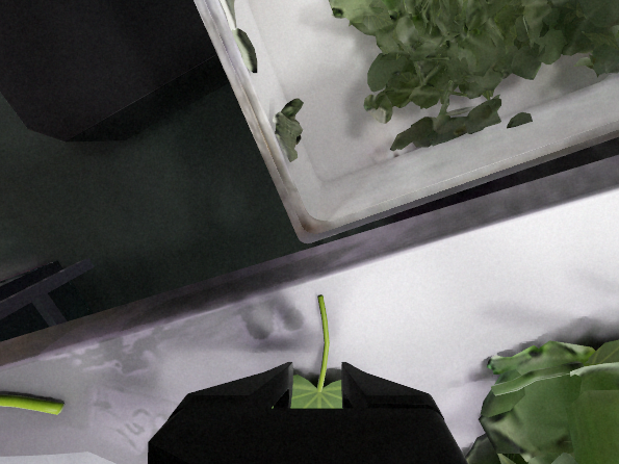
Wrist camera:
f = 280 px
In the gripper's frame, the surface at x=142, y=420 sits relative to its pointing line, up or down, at 51 mm down.
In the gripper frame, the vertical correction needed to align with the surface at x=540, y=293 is 40 mm up.
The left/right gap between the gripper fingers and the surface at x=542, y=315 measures 127 mm to the right.
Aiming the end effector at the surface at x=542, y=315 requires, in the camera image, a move up.
